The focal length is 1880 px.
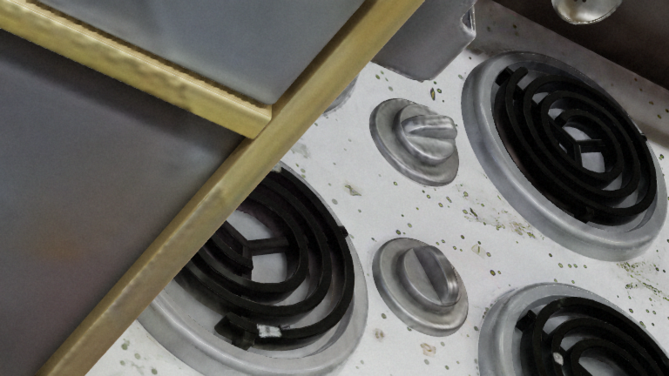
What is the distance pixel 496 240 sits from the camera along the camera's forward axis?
37.32 inches

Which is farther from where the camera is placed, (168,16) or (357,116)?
(357,116)

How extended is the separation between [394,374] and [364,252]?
0.220 feet

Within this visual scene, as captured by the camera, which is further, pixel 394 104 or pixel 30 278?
pixel 394 104

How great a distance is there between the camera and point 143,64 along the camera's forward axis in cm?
58.7

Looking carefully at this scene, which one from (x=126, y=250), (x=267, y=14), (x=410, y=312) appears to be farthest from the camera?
(x=410, y=312)

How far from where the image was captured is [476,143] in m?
0.982

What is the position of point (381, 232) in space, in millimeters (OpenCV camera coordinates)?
(22, 21, 900)

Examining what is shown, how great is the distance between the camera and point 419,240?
0.906 metres

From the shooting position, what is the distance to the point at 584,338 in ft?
3.057

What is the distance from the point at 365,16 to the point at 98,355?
193mm

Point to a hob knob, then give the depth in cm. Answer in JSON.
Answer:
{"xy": [425, 133], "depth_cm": 94.3}

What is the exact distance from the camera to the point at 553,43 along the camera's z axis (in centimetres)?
109.0

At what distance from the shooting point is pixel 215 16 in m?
0.574

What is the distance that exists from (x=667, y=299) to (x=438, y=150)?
0.520ft

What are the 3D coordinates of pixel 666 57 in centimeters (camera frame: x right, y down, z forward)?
(19.7, -7.7, 111.3)

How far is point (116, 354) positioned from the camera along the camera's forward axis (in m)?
0.760

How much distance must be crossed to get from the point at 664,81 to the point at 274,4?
59.7 cm
